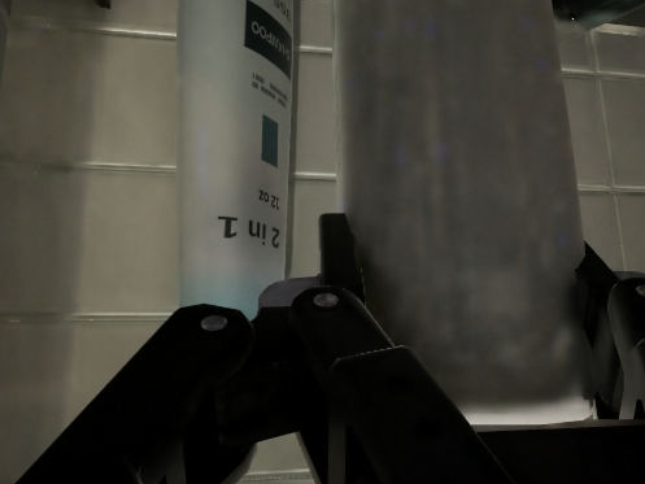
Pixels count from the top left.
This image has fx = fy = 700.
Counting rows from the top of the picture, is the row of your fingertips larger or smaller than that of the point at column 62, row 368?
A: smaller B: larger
A: smaller
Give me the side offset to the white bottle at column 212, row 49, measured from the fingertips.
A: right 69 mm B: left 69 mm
B: left 69 mm
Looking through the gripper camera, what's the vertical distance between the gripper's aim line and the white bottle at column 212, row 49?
Up 19 mm.
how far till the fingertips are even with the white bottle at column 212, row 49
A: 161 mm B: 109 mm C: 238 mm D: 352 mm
A: 161 mm
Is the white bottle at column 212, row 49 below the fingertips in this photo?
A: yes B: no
B: no
